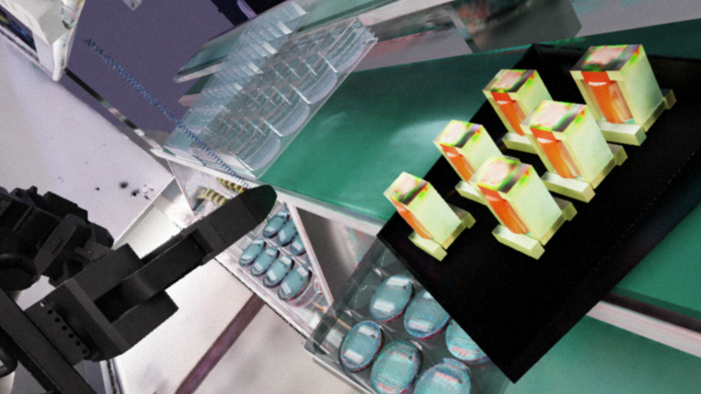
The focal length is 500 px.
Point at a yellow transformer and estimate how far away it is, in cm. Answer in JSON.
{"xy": [551, 135], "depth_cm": 26.1}
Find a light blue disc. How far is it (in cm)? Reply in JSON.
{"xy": [385, 308], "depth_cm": 56.7}
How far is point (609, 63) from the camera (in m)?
0.263
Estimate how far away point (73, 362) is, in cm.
28.9
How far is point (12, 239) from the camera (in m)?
0.719
